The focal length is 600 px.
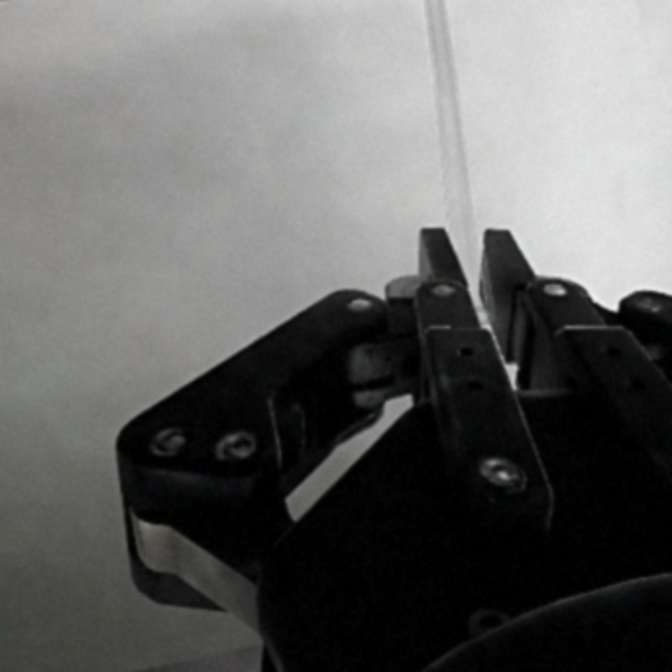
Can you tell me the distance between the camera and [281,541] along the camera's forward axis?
0.079 metres

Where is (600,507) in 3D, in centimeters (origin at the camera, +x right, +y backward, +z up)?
(3.5, -8.1, -2.1)

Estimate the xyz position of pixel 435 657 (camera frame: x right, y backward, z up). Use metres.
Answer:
(0.011, -0.066, -0.031)

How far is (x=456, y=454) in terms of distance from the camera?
0.080 meters

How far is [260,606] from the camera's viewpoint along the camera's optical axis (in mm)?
74

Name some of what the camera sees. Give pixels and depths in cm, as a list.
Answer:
- translucent straw (456, 156): 17.8 cm

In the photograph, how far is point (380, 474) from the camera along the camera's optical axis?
87 mm

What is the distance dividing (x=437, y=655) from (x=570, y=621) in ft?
0.086

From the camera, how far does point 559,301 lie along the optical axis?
12.1 cm

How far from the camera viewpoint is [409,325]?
0.410 feet

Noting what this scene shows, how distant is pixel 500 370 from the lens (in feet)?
0.312

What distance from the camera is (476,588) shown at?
72 mm
